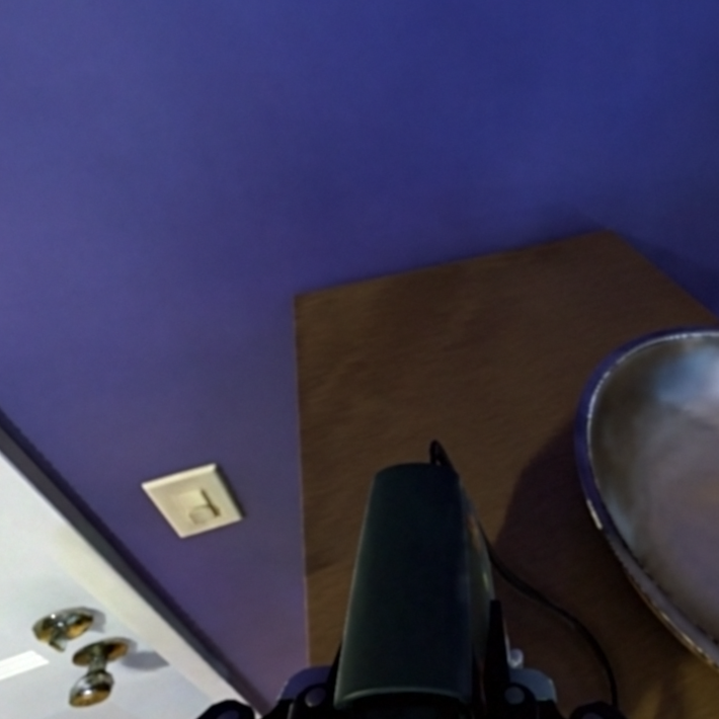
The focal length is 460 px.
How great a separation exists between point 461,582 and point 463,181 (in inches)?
14.97

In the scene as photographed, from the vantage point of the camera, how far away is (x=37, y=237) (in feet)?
1.408

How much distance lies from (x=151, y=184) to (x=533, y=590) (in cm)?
39.7

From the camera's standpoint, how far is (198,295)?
487 millimetres

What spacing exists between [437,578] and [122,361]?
46.6 centimetres

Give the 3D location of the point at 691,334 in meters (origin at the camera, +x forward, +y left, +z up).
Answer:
(0.258, -0.210, 0.015)

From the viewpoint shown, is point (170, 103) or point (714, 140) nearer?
point (170, 103)

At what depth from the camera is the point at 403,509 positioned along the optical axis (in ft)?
0.527

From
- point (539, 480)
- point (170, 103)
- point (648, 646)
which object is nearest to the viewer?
point (648, 646)

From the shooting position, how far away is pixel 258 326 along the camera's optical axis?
0.524 metres

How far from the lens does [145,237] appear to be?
438 mm

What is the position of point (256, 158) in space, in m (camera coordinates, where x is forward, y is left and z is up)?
(0.395, 0.084, 0.177)

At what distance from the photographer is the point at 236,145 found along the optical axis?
1.267 ft

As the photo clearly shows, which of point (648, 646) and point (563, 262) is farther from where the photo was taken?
point (563, 262)

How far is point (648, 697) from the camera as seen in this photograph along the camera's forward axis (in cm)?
22.5

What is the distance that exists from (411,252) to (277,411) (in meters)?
0.261

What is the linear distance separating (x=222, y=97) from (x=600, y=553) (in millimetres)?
409

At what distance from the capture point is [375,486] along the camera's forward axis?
0.574 ft

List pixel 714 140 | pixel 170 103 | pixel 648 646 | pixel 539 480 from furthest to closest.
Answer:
1. pixel 714 140
2. pixel 170 103
3. pixel 539 480
4. pixel 648 646

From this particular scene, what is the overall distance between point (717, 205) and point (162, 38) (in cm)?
61.8

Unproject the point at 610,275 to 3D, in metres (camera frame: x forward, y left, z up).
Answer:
(0.421, -0.256, 0.086)

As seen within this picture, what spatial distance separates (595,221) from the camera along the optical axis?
47.9 cm
